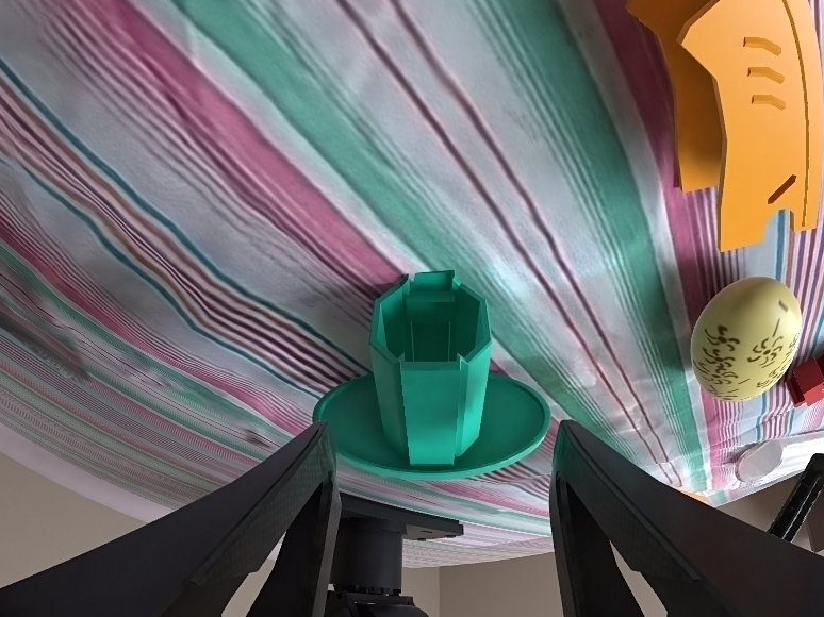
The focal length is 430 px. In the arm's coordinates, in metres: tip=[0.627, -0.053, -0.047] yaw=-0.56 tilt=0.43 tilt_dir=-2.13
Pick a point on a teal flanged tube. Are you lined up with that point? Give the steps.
Teal flanged tube: at (380, 427)
Spot straight below the gripper: (441, 404)
Gap right in the image ≈ -0.021 m
Gap up in the image ≈ -0.039 m
Image right, in the arm's axes = (cos(yaw), sin(yaw)) = (cos(-0.56), sin(-0.56)) = (0.847, -0.531)
Image up, in the arm's axes = (-sin(yaw), cos(yaw)) = (0.531, 0.847)
Move = gap right · image right + gap up · image up = -0.021 · (0.847, -0.531) + (-0.039) · (0.531, 0.847) = (-0.038, -0.022) m
New position = tip + move = (0.627, -0.053) + (-0.038, -0.022) = (0.589, -0.075) m
Distance to move = √((-0.038)² + (-0.022)²) = 0.044 m
Lined up (within 0.02 m)? 0.044 ≥ 0.02, so no
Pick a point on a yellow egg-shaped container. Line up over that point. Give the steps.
Yellow egg-shaped container: at (736, 320)
Spot straight below the gripper: (441, 404)
Gap right in the image ≈ 0.087 m
Gap up in the image ≈ 0.010 m
Image right, in the arm's axes = (cos(yaw), sin(yaw)) = (cos(-0.56), sin(-0.56)) = (0.847, -0.531)
Image up, in the arm's axes = (-sin(yaw), cos(yaw)) = (0.531, 0.847)
Move = gap right · image right + gap up · image up = 0.087 · (0.847, -0.531) + 0.010 · (0.531, 0.847) = (0.079, -0.038) m
New position = tip + move = (0.627, -0.053) + (0.079, -0.038) = (0.706, -0.091) m
Distance to move = √(0.079² + (-0.038)²) = 0.088 m
Lined up before moving (within 0.02 m)? 0.088 ≥ 0.02, so no
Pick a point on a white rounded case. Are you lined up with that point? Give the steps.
White rounded case: at (783, 450)
Spot straight below the gripper: (441, 404)
Gap right in the image ≈ 0.275 m
Gap up in the image ≈ -0.182 m
Image right, in the arm's axes = (cos(yaw), sin(yaw)) = (cos(-0.56), sin(-0.56)) = (0.847, -0.531)
Image up, in the arm's axes = (-sin(yaw), cos(yaw)) = (0.531, 0.847)
Move = gap right · image right + gap up · image up = 0.275 · (0.847, -0.531) + (-0.182) · (0.531, 0.847) = (0.136, -0.300) m
New position = tip + move = (0.627, -0.053) + (0.136, -0.300) = (0.763, -0.353) m
Distance to move = √(0.136² + (-0.300)²) = 0.329 m
Lined up (within 0.02 m)? 0.329 ≥ 0.02, so no
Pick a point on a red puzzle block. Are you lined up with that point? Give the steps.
Red puzzle block: at (812, 380)
Spot straight below the gripper: (441, 404)
Gap right in the image ≈ 0.201 m
Gap up in the image ≈ -0.064 m (measured parallel to the ground, though from here the point appears above the landing spot)
Image right, in the arm's axes = (cos(yaw), sin(yaw)) = (cos(-0.56), sin(-0.56)) = (0.847, -0.531)
Image up, in the arm's axes = (-sin(yaw), cos(yaw)) = (0.531, 0.847)
Move = gap right · image right + gap up · image up = 0.201 · (0.847, -0.531) + (-0.064) · (0.531, 0.847) = (0.136, -0.161) m
New position = tip + move = (0.627, -0.053) + (0.136, -0.161) = (0.763, -0.214) m
Distance to move = √(0.136² + (-0.161)²) = 0.211 m
Lined up (within 0.02 m)? 0.211 ≥ 0.02, so no
